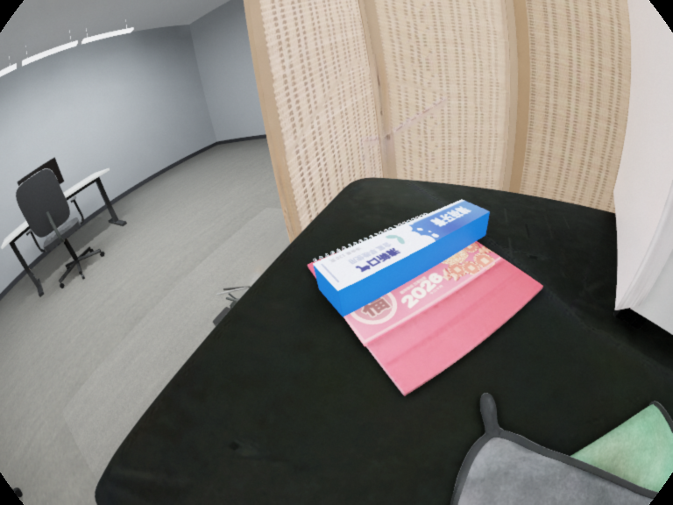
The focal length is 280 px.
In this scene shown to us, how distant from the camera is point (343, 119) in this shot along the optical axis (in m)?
0.64

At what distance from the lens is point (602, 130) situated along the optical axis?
54.9 cm

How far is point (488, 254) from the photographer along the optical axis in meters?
0.31

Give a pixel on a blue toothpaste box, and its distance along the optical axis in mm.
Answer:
[355, 278], 257 mm

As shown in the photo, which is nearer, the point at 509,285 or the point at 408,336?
the point at 408,336

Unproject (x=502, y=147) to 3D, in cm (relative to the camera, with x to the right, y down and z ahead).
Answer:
(57.2, -36.1, 78.8)

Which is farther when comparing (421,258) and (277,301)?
(277,301)

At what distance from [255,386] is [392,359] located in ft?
0.41

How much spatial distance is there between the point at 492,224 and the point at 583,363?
0.827ft

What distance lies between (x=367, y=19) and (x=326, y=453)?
3.003 feet

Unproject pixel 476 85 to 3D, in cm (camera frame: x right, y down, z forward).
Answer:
(43.5, -52.0, 67.7)

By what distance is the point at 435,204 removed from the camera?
0.45m

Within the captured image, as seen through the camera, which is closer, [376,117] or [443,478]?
[443,478]

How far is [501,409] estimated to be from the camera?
0.558 ft

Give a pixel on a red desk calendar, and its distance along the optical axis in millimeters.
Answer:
(446, 302), 269 millimeters

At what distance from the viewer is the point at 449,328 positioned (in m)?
0.24

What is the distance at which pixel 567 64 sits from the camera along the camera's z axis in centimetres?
50.7

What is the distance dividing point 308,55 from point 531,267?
0.57 meters

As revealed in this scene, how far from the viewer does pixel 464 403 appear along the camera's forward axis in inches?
7.24
